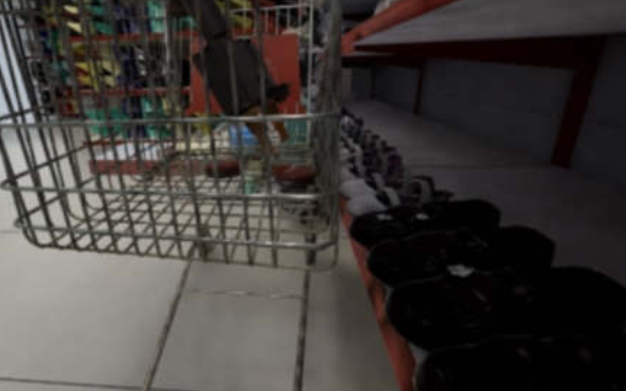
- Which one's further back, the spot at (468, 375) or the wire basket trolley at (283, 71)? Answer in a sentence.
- I think the wire basket trolley at (283, 71).
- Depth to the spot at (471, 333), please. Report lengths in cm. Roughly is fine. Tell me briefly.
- 33 cm.
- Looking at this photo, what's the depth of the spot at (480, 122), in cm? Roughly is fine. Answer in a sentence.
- The camera is 122 cm from the spot at (480, 122).
